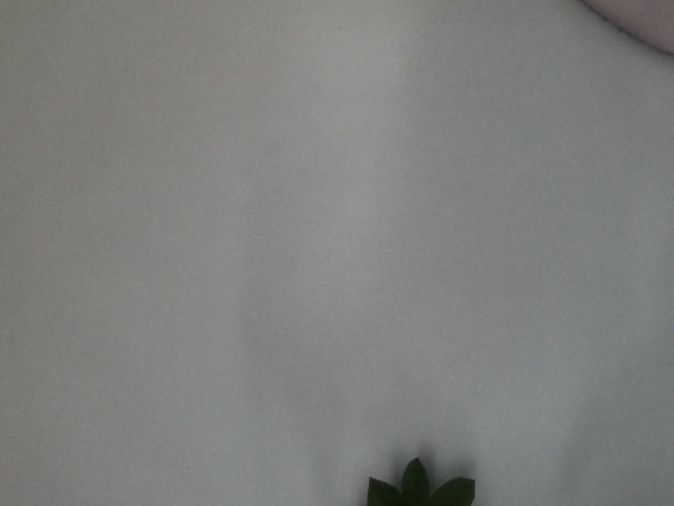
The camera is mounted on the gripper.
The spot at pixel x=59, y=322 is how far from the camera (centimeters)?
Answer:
approximately 14.3cm
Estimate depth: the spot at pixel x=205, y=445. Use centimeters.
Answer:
approximately 13.0cm
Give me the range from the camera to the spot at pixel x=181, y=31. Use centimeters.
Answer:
approximately 13.7cm
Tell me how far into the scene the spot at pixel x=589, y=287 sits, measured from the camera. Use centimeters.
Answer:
approximately 10.9cm
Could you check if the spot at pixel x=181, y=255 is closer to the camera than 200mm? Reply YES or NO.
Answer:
YES
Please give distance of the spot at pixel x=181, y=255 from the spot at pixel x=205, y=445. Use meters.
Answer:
approximately 0.065m
